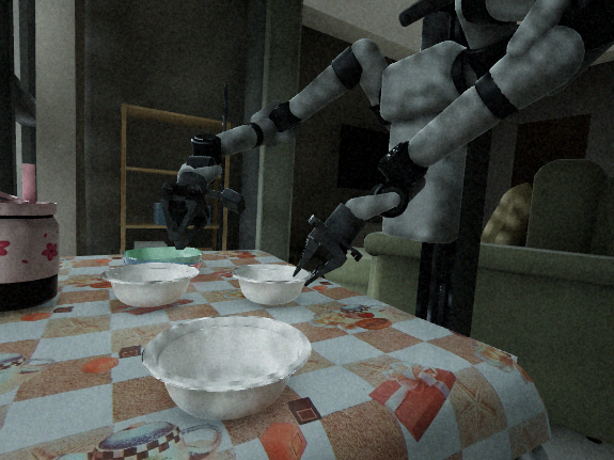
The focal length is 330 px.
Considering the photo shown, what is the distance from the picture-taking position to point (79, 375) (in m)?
0.305

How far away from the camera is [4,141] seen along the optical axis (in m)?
1.366

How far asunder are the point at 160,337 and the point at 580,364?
1239 millimetres

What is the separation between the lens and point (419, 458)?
270 millimetres

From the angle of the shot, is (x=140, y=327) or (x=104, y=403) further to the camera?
(x=140, y=327)

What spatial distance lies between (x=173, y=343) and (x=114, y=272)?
0.286 metres

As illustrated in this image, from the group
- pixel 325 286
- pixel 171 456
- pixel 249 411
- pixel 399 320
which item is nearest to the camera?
pixel 171 456

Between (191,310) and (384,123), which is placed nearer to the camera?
(191,310)

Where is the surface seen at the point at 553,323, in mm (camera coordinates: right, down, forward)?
(775, 295, 1029)

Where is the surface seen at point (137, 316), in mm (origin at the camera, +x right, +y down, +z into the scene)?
(-232, 118, 455)

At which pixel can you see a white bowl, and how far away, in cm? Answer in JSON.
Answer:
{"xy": [254, 276], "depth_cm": 60.0}

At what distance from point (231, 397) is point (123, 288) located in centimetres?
31.0

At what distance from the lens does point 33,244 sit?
448 millimetres

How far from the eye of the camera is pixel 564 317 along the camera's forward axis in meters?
1.013

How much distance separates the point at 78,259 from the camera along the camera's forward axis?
29.83 inches

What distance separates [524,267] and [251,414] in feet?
3.615

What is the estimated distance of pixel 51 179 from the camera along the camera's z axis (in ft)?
6.119

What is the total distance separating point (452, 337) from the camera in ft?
1.406
